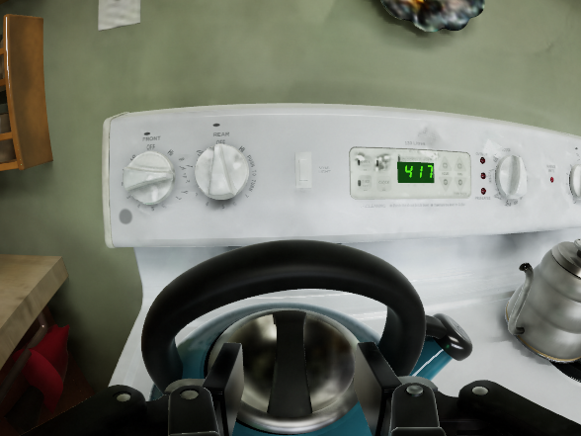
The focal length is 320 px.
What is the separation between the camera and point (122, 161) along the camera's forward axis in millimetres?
289

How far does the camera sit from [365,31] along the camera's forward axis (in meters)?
0.380

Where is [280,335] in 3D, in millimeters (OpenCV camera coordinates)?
(-6, 65, 168)

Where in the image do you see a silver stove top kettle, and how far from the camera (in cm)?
(553, 324), 25.4 cm

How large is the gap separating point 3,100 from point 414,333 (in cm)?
64.7

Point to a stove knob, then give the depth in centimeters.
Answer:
(211,173), 27.1 centimeters

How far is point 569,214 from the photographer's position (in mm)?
333

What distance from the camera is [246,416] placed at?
134 millimetres

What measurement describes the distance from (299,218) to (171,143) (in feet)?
0.484

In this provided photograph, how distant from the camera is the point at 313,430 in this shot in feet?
0.425

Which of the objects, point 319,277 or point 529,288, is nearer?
point 319,277

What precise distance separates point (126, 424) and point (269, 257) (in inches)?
3.31

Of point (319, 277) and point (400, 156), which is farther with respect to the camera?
point (400, 156)

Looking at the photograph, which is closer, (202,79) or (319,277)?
(319,277)

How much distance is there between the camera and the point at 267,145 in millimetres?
298

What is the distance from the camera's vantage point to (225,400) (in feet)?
0.269

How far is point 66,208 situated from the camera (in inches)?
17.63

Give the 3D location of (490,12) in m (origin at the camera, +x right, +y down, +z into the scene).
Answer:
(0.327, -0.335, 0.366)

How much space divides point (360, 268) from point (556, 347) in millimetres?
321
